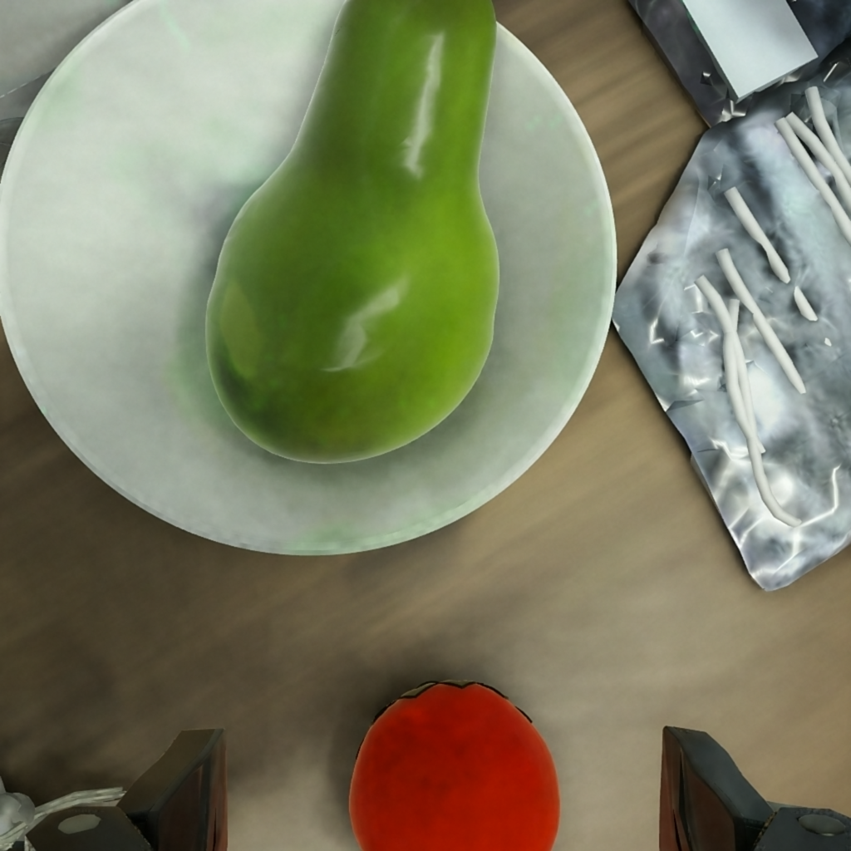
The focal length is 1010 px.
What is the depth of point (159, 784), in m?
0.132
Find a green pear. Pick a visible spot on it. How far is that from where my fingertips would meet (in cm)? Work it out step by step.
Where the fingertips would meet: at (443, 775), depth ≈ 16.6 cm
Green pear: at (350, 221), depth ≈ 18.5 cm
Forward = object depth − fingertip depth = 18.5 − 16.6 = 1.9 cm
Right of the fingertips ≈ -1.7 cm
Down from the fingertips ≈ -9.5 cm
Distance = √(forward² + right² + down²) = √(1.9² + (-1.7)² + (-9.5)²) = 9.8 cm
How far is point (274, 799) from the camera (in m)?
0.236
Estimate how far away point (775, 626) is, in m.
0.255
